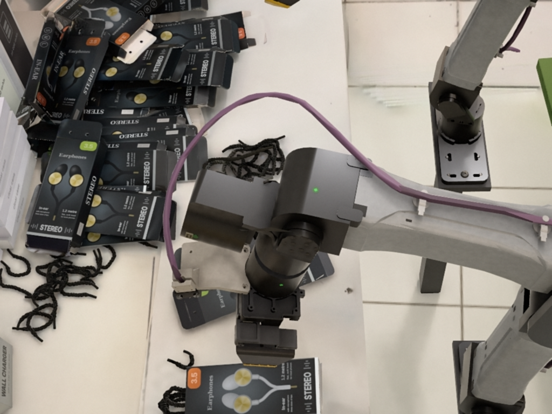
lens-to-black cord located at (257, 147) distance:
1.30m.
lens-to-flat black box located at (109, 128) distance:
1.33m.
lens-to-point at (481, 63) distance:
1.13m.
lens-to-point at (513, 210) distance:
0.67m.
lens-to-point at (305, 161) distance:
0.69m.
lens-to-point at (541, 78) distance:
1.58m.
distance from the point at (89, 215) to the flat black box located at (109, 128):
0.16m.
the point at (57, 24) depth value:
1.42m.
